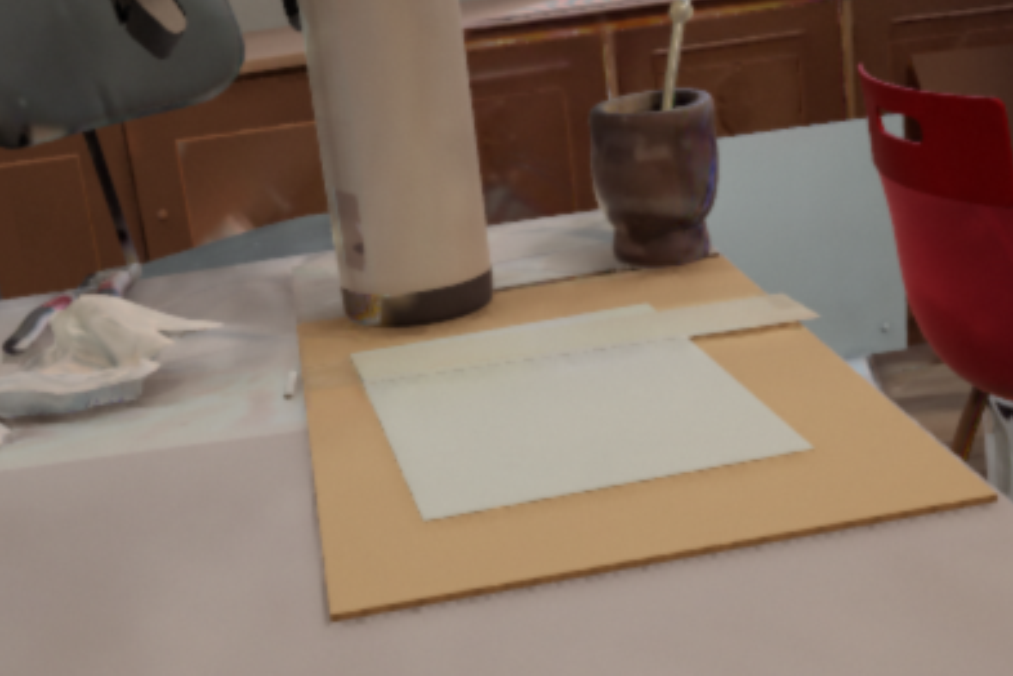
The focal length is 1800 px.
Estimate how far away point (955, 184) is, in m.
2.056
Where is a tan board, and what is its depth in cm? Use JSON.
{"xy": [900, 460], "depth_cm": 70.0}
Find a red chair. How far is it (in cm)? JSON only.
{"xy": [962, 220], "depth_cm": 207.5}
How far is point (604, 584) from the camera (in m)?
0.633
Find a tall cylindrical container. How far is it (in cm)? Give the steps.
Location: (354, 14)
Opposite edges: (317, 137), (473, 117)
Size in pixels = √((473 - 317)² + (137 - 117)²) = 157 px
Actual size ≈ 8.3 cm
Distance from the camera = focal length × actual size / size in pixels = 1800 × 8.3 / 157 = 95.2 cm
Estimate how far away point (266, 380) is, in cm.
92.2
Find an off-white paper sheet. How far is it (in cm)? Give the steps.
Location: (506, 421)
Opposite edges: (392, 454), (746, 389)
Size in pixels = √((746 - 392)² + (454 - 389)²) = 360 px
Actual size ≈ 16.0 cm
Distance from the camera = focal length × actual size / size in pixels = 1800 × 16.0 / 360 = 80.0 cm
